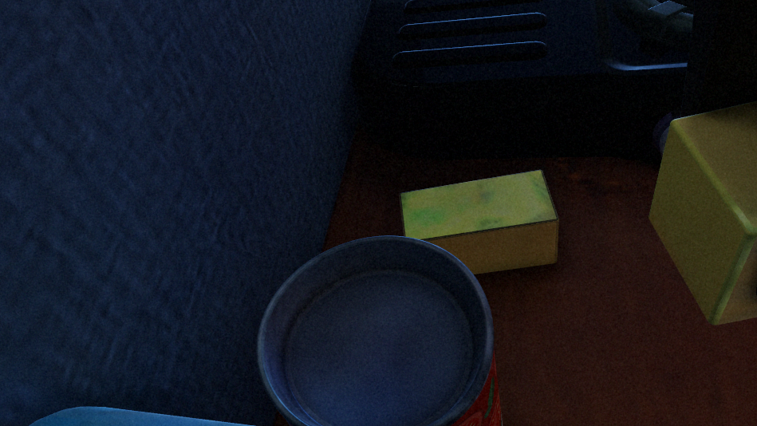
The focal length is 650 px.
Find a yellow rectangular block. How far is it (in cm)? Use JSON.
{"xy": [509, 224], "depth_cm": 25.9}
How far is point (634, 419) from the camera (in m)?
0.23
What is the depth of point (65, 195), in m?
0.15
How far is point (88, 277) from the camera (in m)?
0.16
